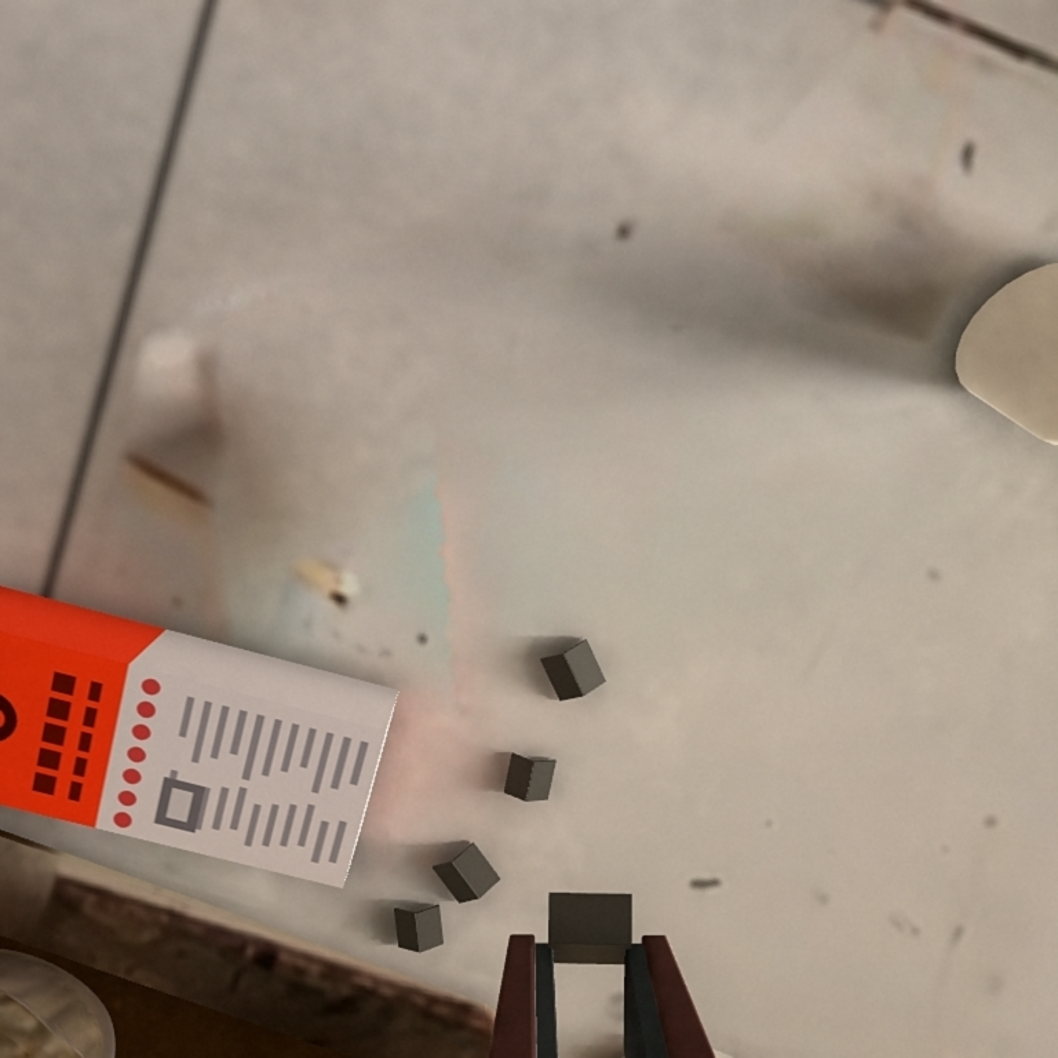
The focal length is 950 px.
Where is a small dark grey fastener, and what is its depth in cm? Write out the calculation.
Location: (593, 919)
Edges: (548, 928), (632, 928)
Apparent size = 632 − 548 = 84 px
Actual size ≈ 1.4 cm
Distance from the camera = focal length × actual size ÷ apparent size = 950 × 1.4 ÷ 84 = 15.8 cm
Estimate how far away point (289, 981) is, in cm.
23.4
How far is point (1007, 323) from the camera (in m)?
0.19
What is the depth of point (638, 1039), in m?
0.14
